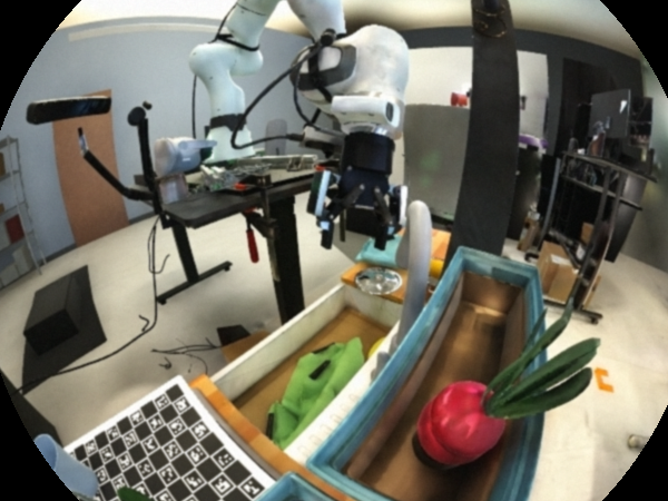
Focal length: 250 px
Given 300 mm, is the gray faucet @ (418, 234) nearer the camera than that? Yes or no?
Yes.
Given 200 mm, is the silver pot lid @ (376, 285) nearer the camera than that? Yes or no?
No.
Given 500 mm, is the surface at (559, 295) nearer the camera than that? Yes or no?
No.
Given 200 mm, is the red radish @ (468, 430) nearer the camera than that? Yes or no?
Yes.
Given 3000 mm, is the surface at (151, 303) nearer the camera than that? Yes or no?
Yes.
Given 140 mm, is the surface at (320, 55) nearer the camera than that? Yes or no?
No.
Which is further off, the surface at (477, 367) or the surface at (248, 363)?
The surface at (248, 363).
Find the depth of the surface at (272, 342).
375 mm.
